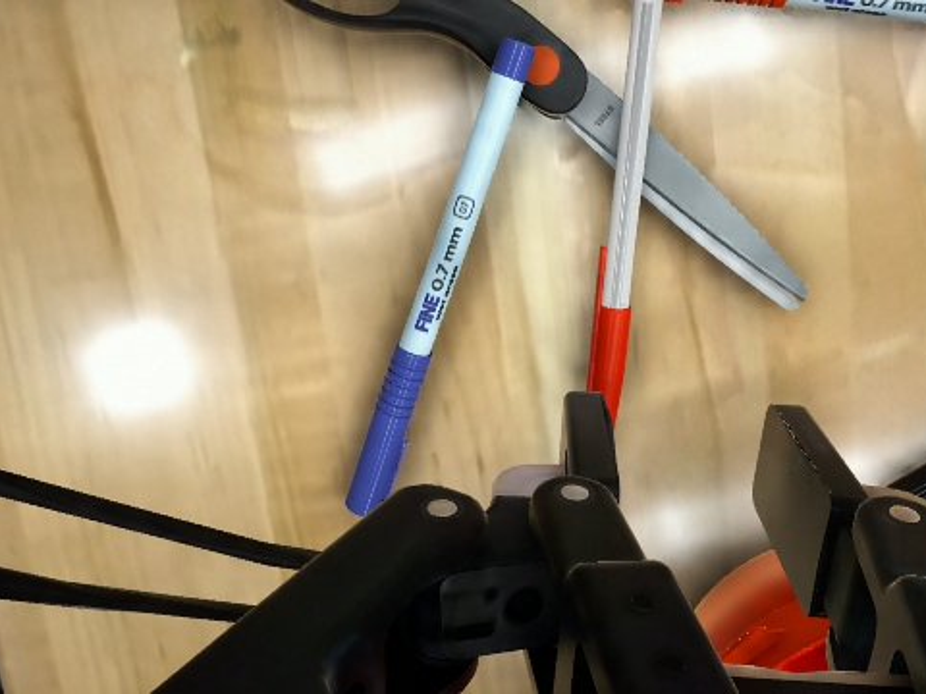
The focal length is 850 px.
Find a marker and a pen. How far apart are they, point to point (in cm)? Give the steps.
Marker: at (462, 203), depth ≈ 22.8 cm
Pen: at (641, 87), depth ≈ 22.4 cm
Gap in the image plane ≈ 5.6 cm
Depth gap = 22.8 - 22.4 = 0.4 cm
Distance = √(gap in the image plane² + depth gap²) = √(5.6² + 0.4²) = 5.6 cm
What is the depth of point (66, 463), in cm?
26.3
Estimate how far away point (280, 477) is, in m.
0.26
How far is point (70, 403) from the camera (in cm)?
26.0
